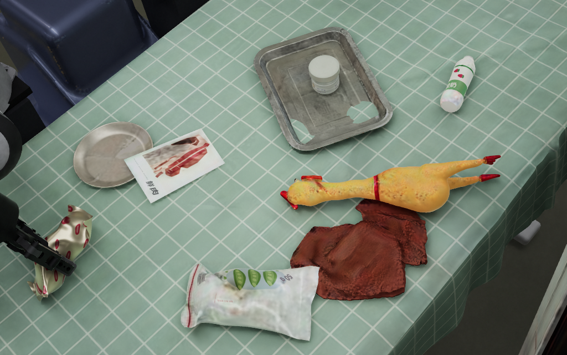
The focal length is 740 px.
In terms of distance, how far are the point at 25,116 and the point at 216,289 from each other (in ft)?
1.901

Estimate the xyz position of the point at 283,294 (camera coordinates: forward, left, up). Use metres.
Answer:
(1.054, 0.000, -0.167)

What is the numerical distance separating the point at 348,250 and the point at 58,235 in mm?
432

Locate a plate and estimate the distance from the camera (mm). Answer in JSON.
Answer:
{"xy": [108, 161], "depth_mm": 1267}

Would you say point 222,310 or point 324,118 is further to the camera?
point 324,118

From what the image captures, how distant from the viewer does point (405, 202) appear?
1104 millimetres

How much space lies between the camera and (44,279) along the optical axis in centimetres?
108.7

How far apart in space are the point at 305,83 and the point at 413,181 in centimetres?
31.9

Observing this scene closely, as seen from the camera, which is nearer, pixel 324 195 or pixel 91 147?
pixel 324 195

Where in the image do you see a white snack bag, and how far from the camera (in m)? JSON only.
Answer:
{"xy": [209, 293], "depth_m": 1.058}

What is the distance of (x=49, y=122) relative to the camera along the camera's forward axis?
1.796 meters

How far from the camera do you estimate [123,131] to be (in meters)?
1.299

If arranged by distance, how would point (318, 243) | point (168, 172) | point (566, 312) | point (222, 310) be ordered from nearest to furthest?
point (566, 312) < point (222, 310) < point (318, 243) < point (168, 172)

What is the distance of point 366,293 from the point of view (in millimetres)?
1063

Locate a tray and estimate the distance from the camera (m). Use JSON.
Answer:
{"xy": [290, 67], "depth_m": 1.340}

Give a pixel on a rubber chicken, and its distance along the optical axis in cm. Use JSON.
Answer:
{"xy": [408, 185], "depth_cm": 109.4}

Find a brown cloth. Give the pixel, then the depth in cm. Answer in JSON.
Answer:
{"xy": [371, 241], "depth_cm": 110.4}

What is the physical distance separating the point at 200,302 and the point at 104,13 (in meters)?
0.708

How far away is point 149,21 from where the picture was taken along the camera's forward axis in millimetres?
1692

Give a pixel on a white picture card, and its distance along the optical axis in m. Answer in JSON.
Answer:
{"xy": [189, 165], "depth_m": 1.237}

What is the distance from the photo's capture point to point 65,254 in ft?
3.641

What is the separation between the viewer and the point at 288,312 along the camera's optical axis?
3.431 feet

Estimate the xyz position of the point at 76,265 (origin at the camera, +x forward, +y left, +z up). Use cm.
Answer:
(111.4, 31.2, -13.3)
